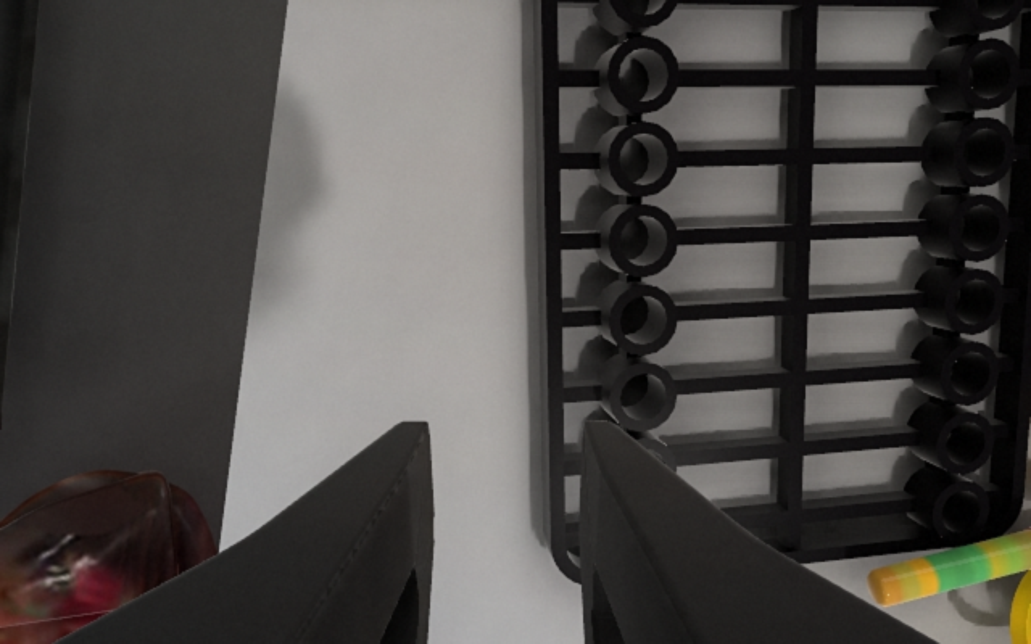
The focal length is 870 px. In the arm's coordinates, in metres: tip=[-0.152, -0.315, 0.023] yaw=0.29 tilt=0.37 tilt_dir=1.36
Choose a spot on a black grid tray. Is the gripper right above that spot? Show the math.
Black grid tray: pixel (938, 514)
Going straight down, the gripper lands at: (433, 336)
Error right in the image ≈ 0.104 m
Error up in the image ≈ -0.039 m
Image right, in the arm's axes = (cos(yaw), sin(yaw)) = (cos(0.29), sin(0.29)) = (0.958, 0.286)
Image up, in the arm's axes = (-sin(yaw), cos(yaw)) = (-0.286, 0.958)
Move = error right × image right + error up × image up = 0.104 × (0.958, 0.286) + (-0.039) × (-0.286, 0.958) = (0.111, -0.008) m
New position = tip + move = (-0.152, -0.315) + (0.111, -0.008) = (-0.041, -0.323) m
Distance to move = √(0.111² + (-0.008)²) = 0.111 m
Lined up (within 0.02 m)? 0.111 ≥ 0.02, so no
